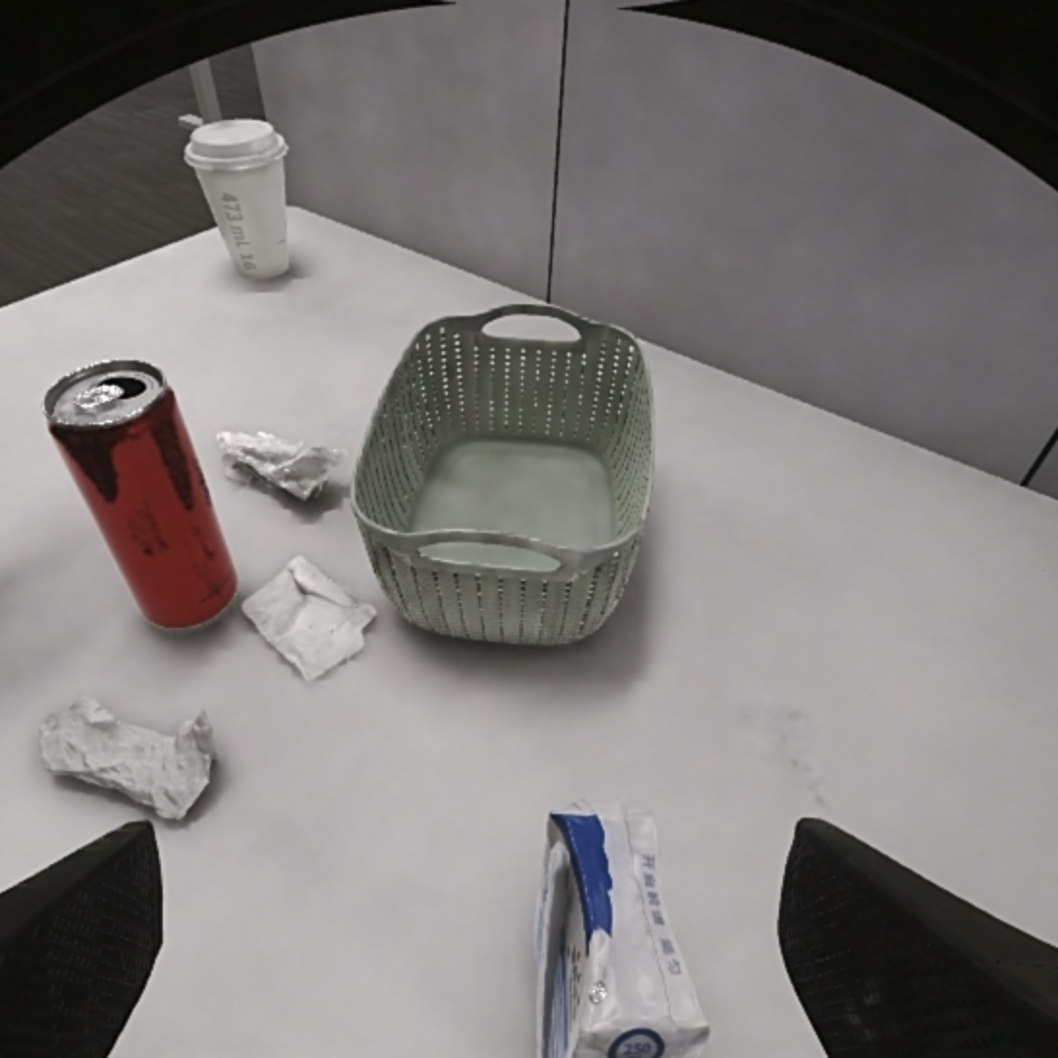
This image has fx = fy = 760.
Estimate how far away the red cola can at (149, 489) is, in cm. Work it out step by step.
Real size ≈ 15.1 cm
Edges: (88, 366), (215, 621)
Apparent size = √((215 - 88)² + (621 - 366)²) = 285 px
Distance = focal length × real size / apparent size = 760 × 15.1 / 285 = 40.3 cm
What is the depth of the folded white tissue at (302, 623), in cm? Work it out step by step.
Real size ≈ 5.4 cm
Edges: (278, 648), (346, 580)
Apparent size = √((346 - 278)² + (648 - 580)²) = 96 px
Distance = focal length × real size / apparent size = 760 × 5.4 / 96 = 42.8 cm
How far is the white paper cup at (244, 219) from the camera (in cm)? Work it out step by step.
Real size ≈ 10.6 cm
Edges: (239, 170), (251, 278)
Apparent size = √((251 - 239)² + (278 - 170)²) = 109 px
Distance = focal length × real size / apparent size = 760 × 10.6 / 109 = 73.9 cm
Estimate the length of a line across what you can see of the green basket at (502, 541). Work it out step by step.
Real size ≈ 16.1 cm
Edges: (358, 450), (650, 492)
Apparent size = √((650 - 358)² + (492 - 450)²) = 295 px
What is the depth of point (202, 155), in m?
0.666
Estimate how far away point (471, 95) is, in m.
0.643
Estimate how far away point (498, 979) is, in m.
0.301
